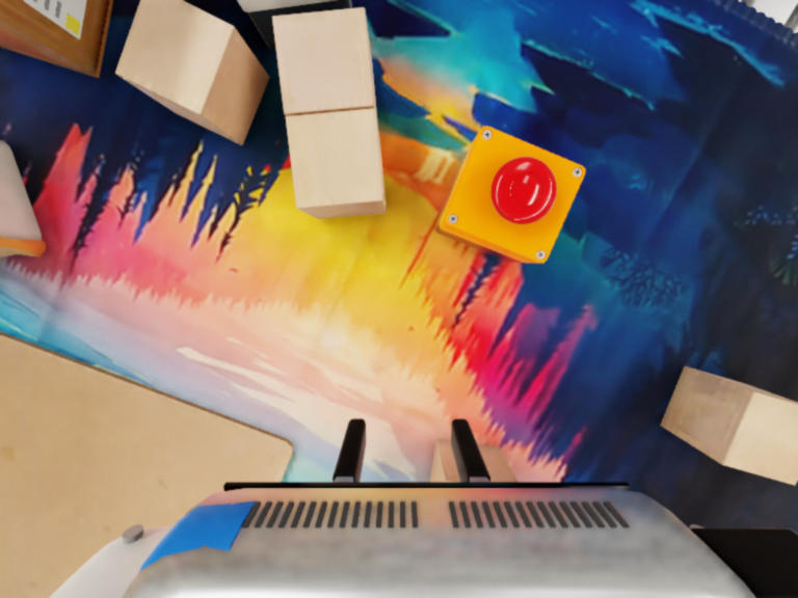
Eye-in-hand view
Range to the orange button box seen at (502, 219)? Round it. Reply in plain English.
Answer: Estimated at 22 cm.
How far are the orange button box seen at (502, 219) and the wooden block seen at (325, 190) from each other? Round it. Reply in plain English.
Answer: It comes to 12 cm.
I'd like to know the width of the orange button box seen at (502, 219). Round it. Reply in plain English.
Answer: That'd be about 8 cm.
How wide is the wooden block seen at (325, 190), for grasping purposes? Round it. Reply in plain English.
Answer: Something like 6 cm.
Could you estimate how far the wooden block seen at (325, 190) is from the camera? Round it. Reply in plain English.
Answer: Close to 22 cm.
